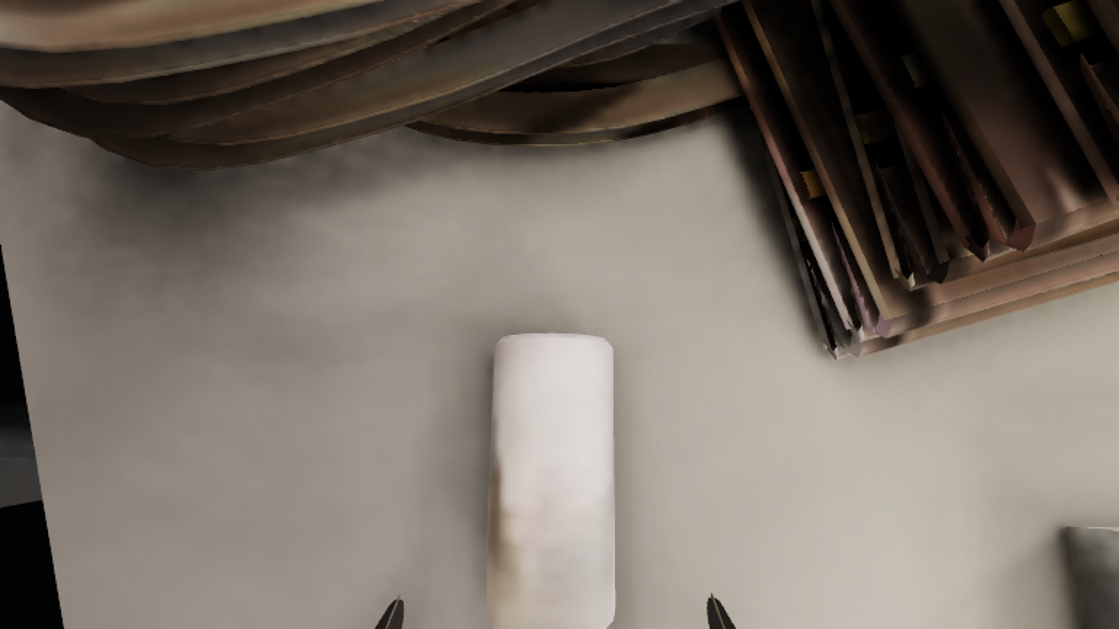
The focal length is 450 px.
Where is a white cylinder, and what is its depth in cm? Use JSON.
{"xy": [555, 450], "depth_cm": 11.3}
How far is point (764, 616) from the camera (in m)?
0.139
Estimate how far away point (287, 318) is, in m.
0.155
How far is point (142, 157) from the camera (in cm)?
12.6
